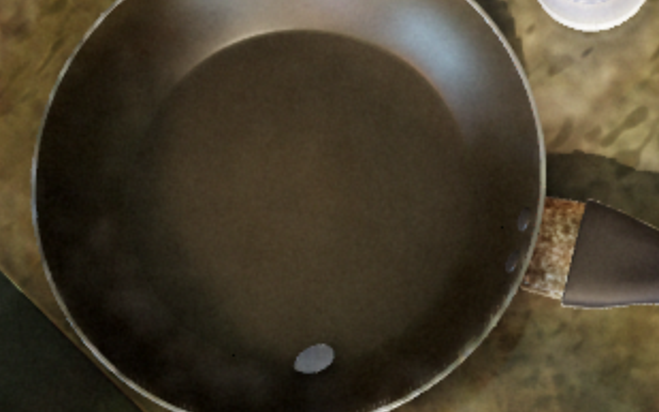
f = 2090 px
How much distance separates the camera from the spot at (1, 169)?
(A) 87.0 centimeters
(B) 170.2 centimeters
A
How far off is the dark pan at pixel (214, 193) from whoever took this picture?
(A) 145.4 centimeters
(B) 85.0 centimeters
B
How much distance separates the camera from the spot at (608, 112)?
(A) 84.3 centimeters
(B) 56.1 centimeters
A
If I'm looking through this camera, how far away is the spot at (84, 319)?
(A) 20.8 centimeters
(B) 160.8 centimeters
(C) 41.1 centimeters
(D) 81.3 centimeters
D
